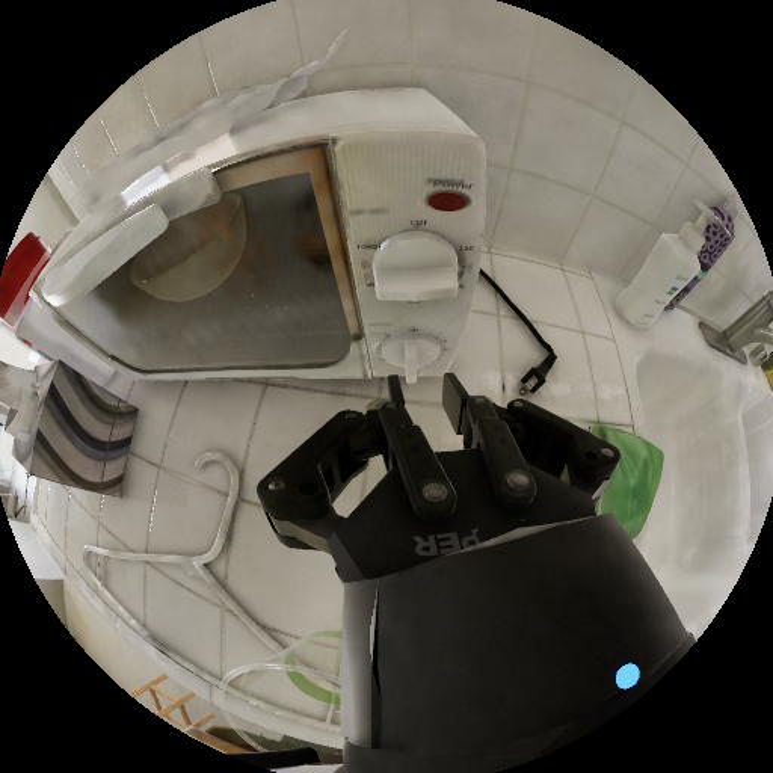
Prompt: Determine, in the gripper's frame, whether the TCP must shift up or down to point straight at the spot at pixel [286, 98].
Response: In the gripper's frame, the vertical direction toward the spot at pixel [286, 98] is up.

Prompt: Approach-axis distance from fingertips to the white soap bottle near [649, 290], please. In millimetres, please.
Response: 75 mm or so.

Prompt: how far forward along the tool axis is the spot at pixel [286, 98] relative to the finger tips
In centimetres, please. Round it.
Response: 6 cm from the fingertips.

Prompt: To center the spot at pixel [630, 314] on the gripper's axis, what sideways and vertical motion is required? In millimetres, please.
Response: The gripper should go 309 mm right and 51 mm up.

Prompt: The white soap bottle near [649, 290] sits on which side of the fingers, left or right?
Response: Right, judging by the image.

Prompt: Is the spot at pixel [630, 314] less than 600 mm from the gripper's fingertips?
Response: Yes.

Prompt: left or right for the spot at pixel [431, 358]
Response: Right, as far as I can tell.

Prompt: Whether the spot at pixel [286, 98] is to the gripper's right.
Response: No.

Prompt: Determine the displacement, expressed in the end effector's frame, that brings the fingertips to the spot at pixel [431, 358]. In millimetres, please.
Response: The fingertips will meet the spot at pixel [431, 358] after a gripper-frame move of 11 mm right, 11 mm up and 25 mm forward.

